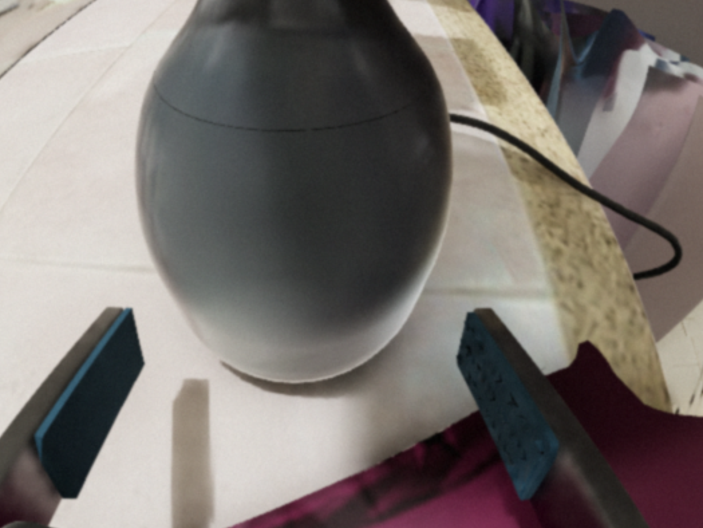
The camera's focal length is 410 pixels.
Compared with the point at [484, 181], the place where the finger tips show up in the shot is lower.
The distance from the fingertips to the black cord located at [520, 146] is 7.7 inches.
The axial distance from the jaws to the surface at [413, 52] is 0.9 inches.
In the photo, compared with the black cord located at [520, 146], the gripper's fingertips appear lower.
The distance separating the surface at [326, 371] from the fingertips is 1.0 inches.
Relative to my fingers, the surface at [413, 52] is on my right.
